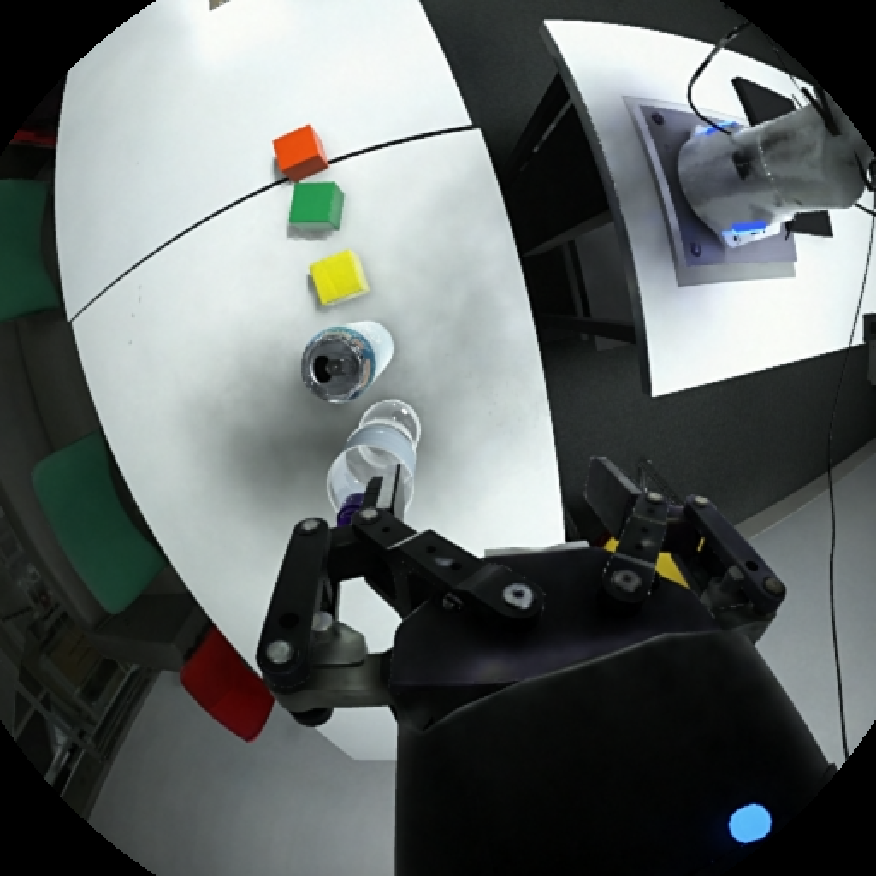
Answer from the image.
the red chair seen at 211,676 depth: 32.5 inches.
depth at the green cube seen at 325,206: 12.8 inches.
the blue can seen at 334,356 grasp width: 2.5 inches.
